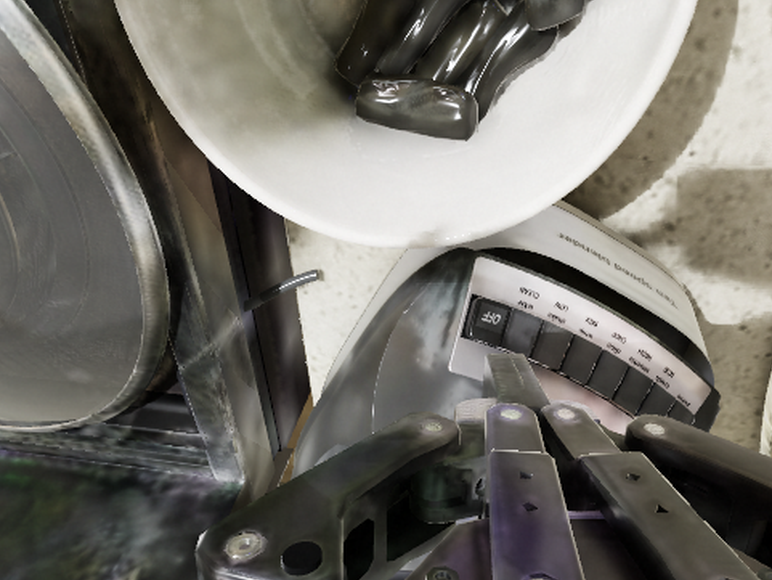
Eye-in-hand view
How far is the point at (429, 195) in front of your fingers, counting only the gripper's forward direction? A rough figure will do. 5 cm
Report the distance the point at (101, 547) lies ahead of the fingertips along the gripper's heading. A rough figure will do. 8 cm
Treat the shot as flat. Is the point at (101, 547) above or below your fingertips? Below
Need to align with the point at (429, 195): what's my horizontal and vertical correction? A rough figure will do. Left: 2 cm and up: 5 cm
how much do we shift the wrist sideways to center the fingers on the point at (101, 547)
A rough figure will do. Left: 19 cm
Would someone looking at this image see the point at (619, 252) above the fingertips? Yes
